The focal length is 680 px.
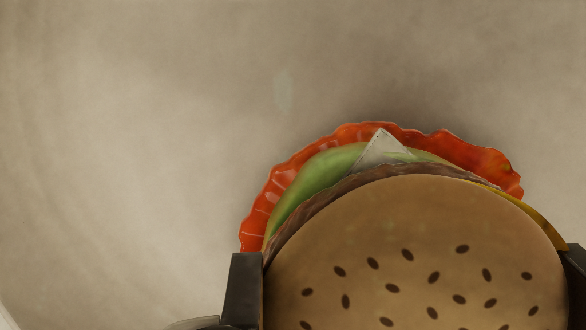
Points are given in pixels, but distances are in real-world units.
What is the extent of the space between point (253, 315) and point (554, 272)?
6.3cm

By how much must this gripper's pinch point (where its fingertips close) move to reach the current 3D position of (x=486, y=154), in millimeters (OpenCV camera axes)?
(24, -29, 8)

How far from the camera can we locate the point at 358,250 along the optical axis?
5.32 inches

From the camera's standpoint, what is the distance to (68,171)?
208 mm

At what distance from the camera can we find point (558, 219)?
220mm

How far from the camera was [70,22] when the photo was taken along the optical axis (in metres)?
0.20

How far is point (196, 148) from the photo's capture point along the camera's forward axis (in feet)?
0.69

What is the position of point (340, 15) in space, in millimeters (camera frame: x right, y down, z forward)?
(14, -44, 199)

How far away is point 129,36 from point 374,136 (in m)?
0.08

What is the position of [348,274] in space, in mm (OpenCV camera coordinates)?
(11, 22, 135)

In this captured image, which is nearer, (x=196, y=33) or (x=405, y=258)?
(x=405, y=258)

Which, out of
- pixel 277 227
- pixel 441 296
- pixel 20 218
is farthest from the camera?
pixel 20 218

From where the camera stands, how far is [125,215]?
8.46 inches

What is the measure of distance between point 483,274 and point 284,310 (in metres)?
0.04

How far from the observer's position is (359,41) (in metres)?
0.20

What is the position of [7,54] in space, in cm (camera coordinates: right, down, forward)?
(-8.0, -3.1, 19.1)

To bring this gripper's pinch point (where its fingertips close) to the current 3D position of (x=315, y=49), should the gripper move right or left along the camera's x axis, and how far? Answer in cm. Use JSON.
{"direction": "left", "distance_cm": 1.9}

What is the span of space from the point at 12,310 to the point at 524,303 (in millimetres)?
136

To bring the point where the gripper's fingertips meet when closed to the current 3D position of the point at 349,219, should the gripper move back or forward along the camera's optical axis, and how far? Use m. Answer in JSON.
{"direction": "back", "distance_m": 0.027}

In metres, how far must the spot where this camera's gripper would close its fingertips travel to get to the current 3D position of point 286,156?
0.06

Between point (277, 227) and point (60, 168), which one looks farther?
point (60, 168)

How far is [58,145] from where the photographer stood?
0.20 metres

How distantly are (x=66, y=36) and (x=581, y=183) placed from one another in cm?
16.6

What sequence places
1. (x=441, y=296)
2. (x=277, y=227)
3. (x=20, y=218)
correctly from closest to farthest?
(x=441, y=296)
(x=277, y=227)
(x=20, y=218)

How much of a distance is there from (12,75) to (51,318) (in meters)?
0.07

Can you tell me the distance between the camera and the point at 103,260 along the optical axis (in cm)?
21.4

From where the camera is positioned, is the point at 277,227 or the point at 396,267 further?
the point at 277,227
